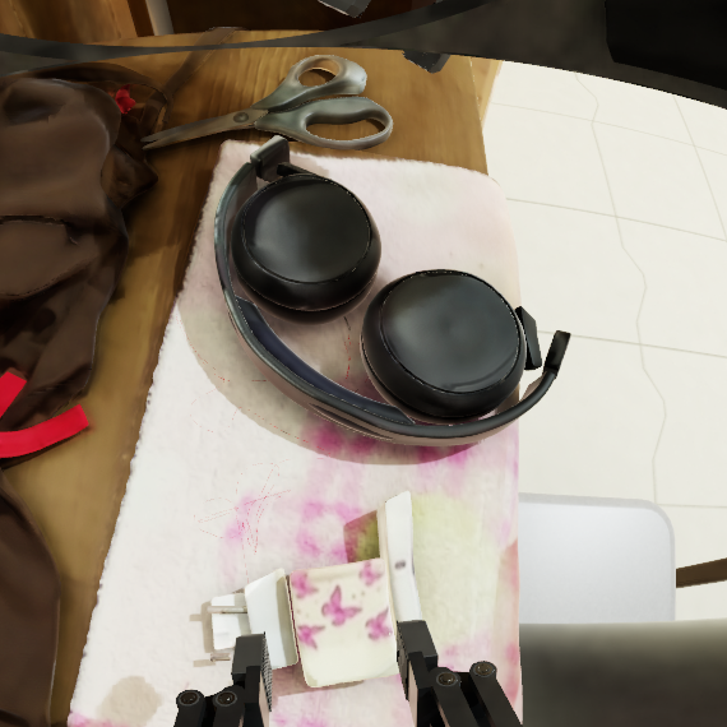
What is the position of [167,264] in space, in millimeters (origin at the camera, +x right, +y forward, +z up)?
(-99, 291, 52)

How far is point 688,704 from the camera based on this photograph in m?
0.186

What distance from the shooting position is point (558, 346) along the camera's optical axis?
10.19 inches

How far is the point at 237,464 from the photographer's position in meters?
0.248

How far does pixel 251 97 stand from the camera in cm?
34.6

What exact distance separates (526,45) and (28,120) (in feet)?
1.016

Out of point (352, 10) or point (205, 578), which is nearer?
point (352, 10)

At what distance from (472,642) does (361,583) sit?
5.9cm

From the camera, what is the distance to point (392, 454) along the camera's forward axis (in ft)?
0.834

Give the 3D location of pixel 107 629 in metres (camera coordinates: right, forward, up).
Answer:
(-0.106, 0.214, -0.111)

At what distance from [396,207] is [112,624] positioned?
0.809 ft

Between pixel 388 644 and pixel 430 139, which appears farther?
pixel 430 139

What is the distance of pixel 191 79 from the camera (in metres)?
0.353

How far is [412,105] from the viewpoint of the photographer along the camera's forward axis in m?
0.350

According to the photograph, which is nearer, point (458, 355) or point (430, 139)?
point (458, 355)

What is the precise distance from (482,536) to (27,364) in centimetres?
21.8

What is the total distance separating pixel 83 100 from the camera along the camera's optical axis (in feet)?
0.900
